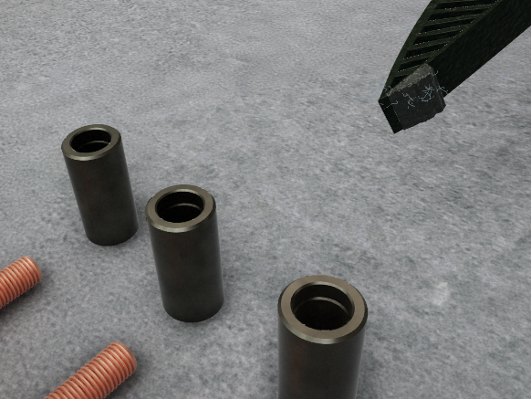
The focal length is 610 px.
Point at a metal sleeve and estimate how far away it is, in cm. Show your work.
Location: (309, 353)
Endpoints: (278, 355), (362, 355)
Size in the image = 362 - 278 = 84 px
Real size ≈ 1.7 cm
Depth = focal length × real size / size in the image = 610 × 1.7 / 84 = 12.3 cm
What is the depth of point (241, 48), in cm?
29.3
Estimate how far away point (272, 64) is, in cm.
27.8
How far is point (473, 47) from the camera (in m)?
0.153
